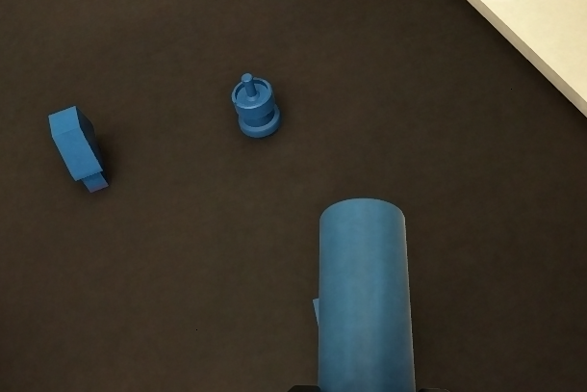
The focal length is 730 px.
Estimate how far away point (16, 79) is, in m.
0.287
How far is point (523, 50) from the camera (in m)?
0.248
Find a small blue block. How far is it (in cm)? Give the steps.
Pixel: (76, 125)
Endpoints: (64, 109), (94, 190)
Apparent size = √((94 - 64)² + (190 - 109)²) = 86 px
True size ≈ 2.9 cm
Depth = focal length × true size / apparent size = 730 × 2.9 / 86 = 24.6 cm
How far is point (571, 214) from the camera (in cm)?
21.3
